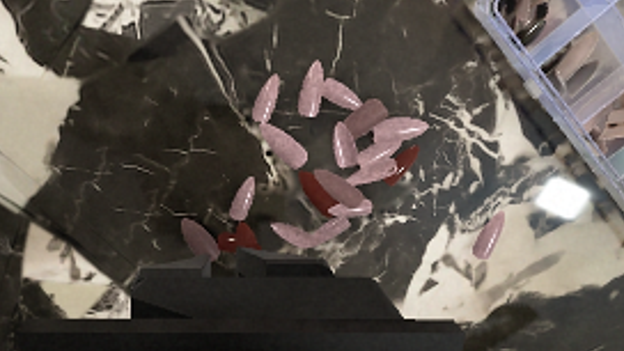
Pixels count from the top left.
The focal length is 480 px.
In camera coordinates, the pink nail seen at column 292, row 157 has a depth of 21.9 centimetres.
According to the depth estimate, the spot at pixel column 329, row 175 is 22.7 centimetres from the camera.
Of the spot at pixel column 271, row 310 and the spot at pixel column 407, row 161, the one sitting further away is the spot at pixel column 407, row 161.
